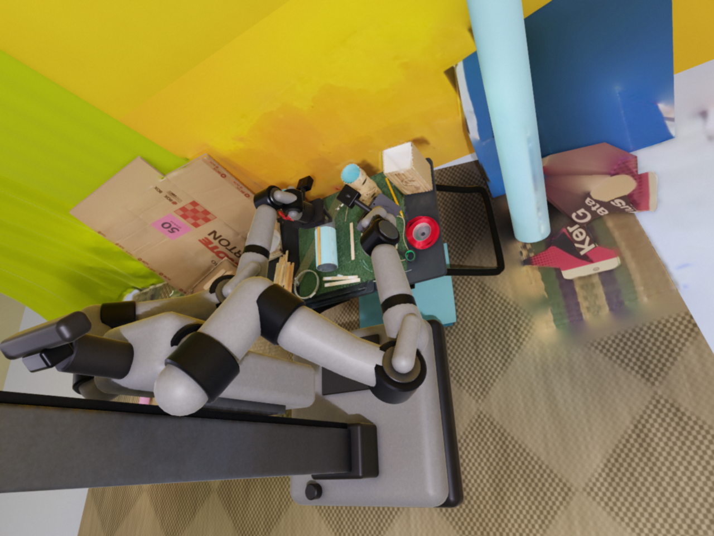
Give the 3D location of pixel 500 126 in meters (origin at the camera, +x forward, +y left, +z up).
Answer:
(1.084, -0.347, 0.342)

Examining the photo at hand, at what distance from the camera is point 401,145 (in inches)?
49.30

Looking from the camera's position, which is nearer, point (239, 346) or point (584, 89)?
point (239, 346)

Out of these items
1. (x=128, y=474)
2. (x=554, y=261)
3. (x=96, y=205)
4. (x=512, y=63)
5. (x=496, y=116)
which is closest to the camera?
(x=128, y=474)

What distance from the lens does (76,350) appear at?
25.38 inches

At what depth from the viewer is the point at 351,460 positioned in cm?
110.0

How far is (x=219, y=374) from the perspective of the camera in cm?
65.2

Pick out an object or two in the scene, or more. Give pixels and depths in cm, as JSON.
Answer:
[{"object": "red ribbon spool", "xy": [425, 232], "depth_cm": 126.6}, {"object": "flat red cardboard", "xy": [565, 251], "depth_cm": 125.4}, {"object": "maroon printed cardboard", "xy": [588, 194], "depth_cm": 124.4}, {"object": "light blue tube", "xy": [324, 239], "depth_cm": 138.2}, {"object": "long light blue cylinder", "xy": [512, 134], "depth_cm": 108.1}, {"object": "square wooden stick box", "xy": [414, 166], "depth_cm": 120.5}]

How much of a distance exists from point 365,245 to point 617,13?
2.619 ft

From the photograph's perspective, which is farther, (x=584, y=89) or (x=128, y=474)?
(x=584, y=89)

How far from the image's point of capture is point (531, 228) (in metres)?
1.240

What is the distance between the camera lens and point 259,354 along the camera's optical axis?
882 mm

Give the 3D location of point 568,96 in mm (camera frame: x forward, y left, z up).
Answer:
(1176, -555, 448)

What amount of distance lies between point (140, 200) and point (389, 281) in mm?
1182

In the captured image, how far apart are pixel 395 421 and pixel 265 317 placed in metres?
0.599

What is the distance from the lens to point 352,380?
1264mm

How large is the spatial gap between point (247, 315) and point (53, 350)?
26.4 centimetres

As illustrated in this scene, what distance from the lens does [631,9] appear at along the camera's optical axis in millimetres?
1010
